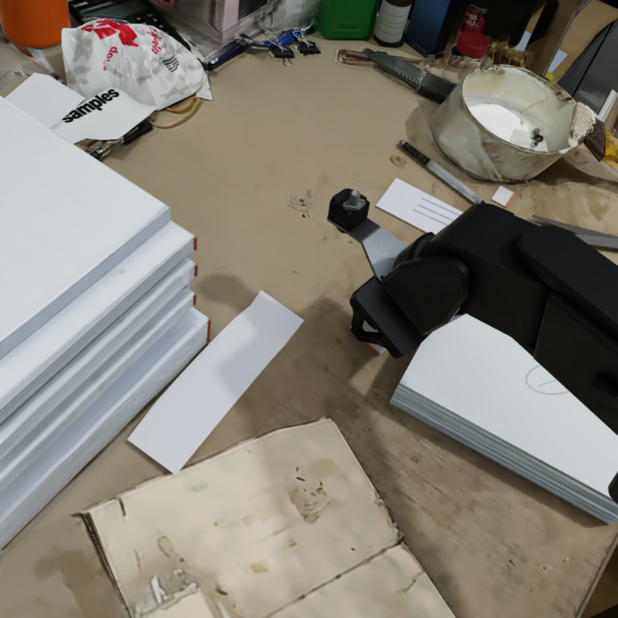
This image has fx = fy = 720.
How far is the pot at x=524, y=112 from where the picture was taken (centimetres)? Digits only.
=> 91.8
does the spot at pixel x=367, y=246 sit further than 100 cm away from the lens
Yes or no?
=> no
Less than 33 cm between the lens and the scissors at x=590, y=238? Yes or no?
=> no
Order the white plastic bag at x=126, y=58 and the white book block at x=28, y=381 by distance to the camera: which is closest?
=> white book block
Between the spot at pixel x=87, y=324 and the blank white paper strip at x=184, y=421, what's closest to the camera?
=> spot at pixel x=87, y=324
